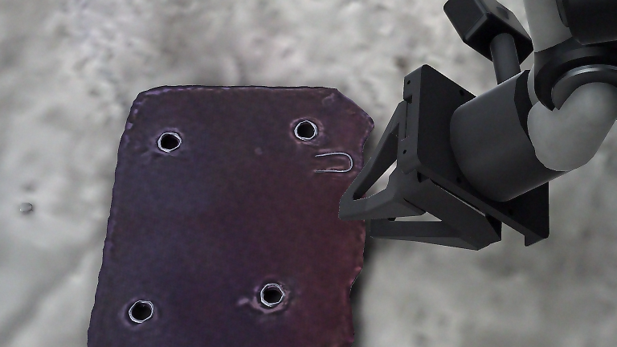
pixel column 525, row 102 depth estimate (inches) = 29
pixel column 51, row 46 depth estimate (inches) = 37
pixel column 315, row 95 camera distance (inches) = 36
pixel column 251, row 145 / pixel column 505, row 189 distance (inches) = 7
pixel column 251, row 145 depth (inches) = 35
